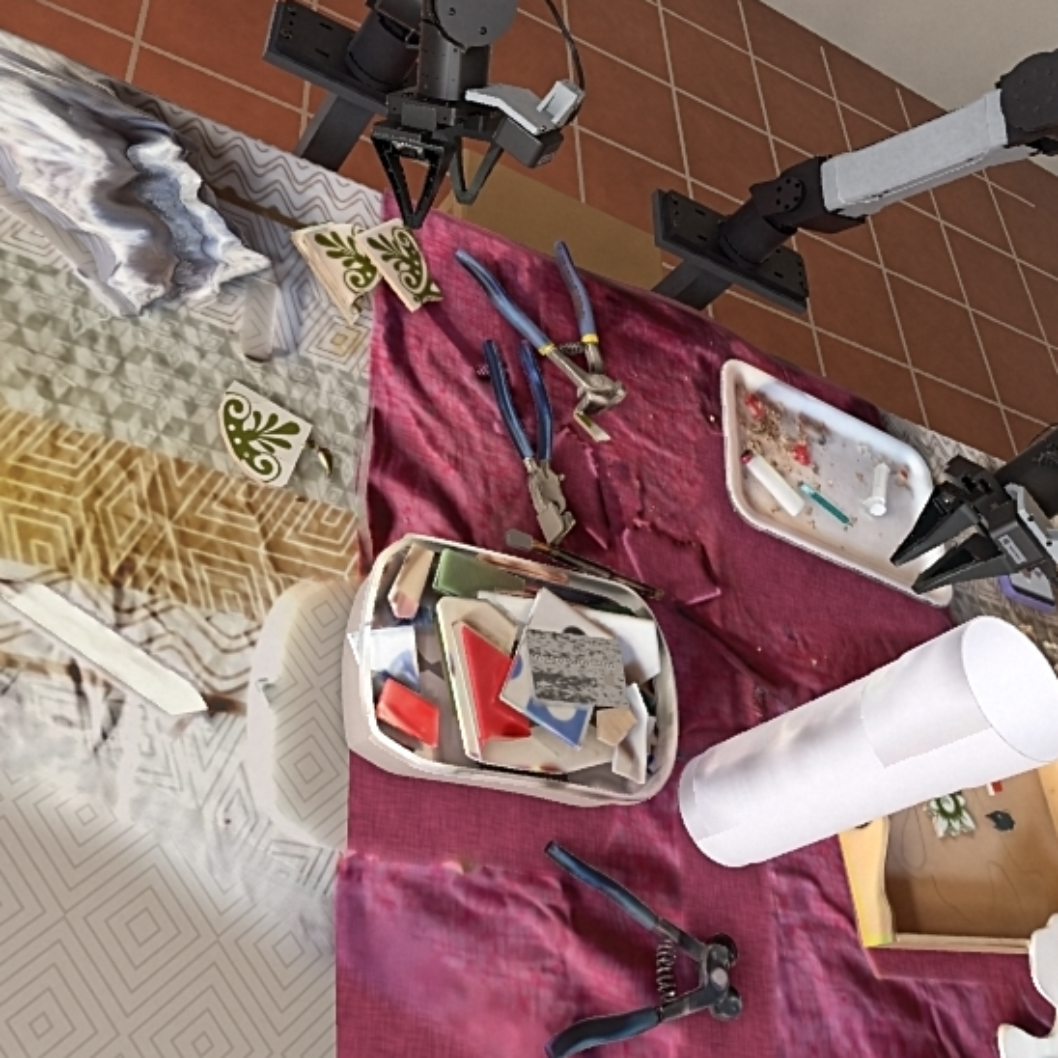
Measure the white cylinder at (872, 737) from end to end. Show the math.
Physical span ≈ 27.7 cm
Endpoints: (679, 804), (1054, 675)
Span in pixels = √((1054 - 679)² + (804 - 675)²) = 397 px
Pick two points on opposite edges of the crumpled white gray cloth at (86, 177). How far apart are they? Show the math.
Physical span ≈ 11.5 cm
Endpoints: (48, 217), (149, 114)
Span in pixels = √((149 - 48)² + (217 - 114)²) = 144 px
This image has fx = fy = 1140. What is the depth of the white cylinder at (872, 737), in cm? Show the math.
Depth = focal length × physical span / span in pixels = 1140 × 27.7 / 397 = 79.5 cm
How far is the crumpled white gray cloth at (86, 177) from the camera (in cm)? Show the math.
Depth = focal length × physical span / span in pixels = 1140 × 11.5 / 144 = 91.0 cm
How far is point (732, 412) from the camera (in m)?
1.11
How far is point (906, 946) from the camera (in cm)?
90.6
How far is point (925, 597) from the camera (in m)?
1.12
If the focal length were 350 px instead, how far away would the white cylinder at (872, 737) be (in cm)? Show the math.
Depth = focal length × physical span / span in pixels = 350 × 27.7 / 397 = 24.4 cm
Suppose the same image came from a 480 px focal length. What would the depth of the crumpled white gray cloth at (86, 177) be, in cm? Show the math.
Depth = focal length × physical span / span in pixels = 480 × 11.5 / 144 = 38.3 cm
